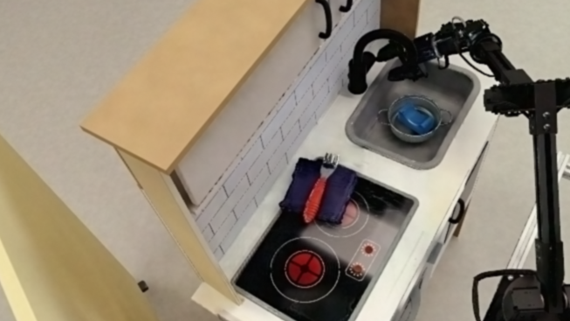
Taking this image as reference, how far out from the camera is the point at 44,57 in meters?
2.200

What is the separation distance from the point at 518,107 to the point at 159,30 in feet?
5.896

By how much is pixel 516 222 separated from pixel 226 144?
1241 mm

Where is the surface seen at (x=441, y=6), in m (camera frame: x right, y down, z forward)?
(0.593, -0.584, 2.097)

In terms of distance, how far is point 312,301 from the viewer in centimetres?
82.6

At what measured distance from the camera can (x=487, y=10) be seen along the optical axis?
2059mm

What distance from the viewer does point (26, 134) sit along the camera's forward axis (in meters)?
1.987

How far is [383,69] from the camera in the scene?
3.468 ft

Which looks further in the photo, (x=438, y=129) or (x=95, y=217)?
(x=95, y=217)

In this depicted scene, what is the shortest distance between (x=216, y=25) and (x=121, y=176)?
1381mm

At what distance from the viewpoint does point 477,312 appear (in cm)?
74.3

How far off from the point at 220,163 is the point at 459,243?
1144 mm

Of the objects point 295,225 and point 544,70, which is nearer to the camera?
point 295,225

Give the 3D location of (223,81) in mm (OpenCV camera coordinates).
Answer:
(-58, -73, 511)

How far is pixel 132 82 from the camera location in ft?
1.720

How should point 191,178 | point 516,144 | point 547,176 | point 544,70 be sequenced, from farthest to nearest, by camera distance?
point 544,70 > point 516,144 > point 547,176 > point 191,178

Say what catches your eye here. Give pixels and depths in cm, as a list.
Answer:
- purple folded cloth (335,197): 90.0 cm
- silver metal pot (426,108): 107.5 cm

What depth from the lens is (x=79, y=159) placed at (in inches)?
74.61
